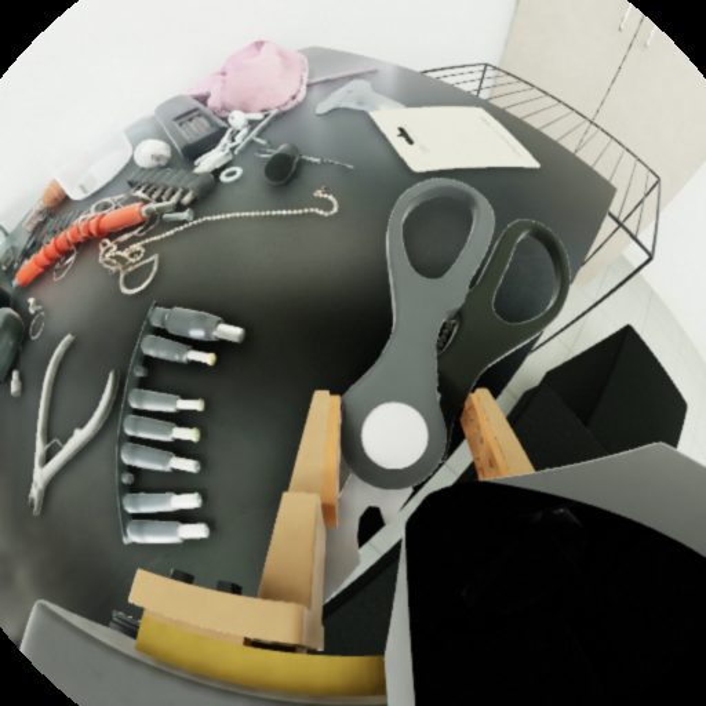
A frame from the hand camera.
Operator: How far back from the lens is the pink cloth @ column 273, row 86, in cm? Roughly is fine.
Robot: 19 cm
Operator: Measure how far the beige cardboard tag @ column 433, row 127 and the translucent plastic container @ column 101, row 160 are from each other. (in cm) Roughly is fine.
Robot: 29 cm
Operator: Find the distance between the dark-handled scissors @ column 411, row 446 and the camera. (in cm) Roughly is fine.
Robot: 8 cm
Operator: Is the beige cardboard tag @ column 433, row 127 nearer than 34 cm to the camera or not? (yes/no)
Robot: yes
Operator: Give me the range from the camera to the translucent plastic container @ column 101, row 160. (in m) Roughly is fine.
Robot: 0.17 m
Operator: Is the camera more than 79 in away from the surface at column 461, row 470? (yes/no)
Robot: no
